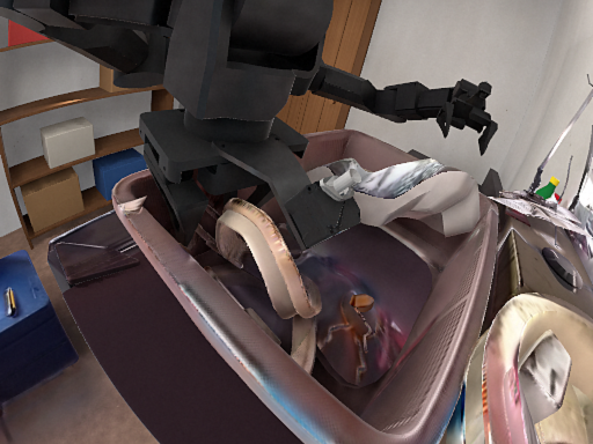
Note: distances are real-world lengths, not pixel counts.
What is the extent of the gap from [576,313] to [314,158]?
32.1cm

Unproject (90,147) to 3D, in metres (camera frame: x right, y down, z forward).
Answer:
(-1.423, -0.517, 1.581)

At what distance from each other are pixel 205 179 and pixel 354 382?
0.157m

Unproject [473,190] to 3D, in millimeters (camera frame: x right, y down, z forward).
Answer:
(173, -31, 242)

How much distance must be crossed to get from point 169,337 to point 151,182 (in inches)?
4.58

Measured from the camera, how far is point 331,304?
0.682ft

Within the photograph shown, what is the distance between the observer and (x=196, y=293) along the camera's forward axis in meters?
0.116

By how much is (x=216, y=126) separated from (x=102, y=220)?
217 millimetres

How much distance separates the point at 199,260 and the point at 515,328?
233 mm

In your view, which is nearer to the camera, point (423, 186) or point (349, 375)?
point (349, 375)

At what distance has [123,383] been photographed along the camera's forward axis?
0.147 m

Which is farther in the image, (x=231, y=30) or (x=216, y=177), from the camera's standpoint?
(x=216, y=177)

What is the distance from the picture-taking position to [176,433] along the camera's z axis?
0.434ft

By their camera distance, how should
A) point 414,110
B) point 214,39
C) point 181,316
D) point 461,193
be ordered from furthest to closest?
point 414,110, point 461,193, point 181,316, point 214,39

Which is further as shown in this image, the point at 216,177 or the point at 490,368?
the point at 216,177

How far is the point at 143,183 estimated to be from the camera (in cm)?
18.5

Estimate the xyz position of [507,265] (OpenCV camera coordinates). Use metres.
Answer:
(0.198, 0.041, 0.215)

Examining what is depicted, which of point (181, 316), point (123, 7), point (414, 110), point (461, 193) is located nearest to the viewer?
point (123, 7)

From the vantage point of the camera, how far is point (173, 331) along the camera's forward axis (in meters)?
0.193

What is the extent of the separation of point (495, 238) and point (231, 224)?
9.01 inches

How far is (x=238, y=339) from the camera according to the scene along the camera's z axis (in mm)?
102

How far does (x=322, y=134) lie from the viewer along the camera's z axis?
344mm

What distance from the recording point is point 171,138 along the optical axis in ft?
0.475
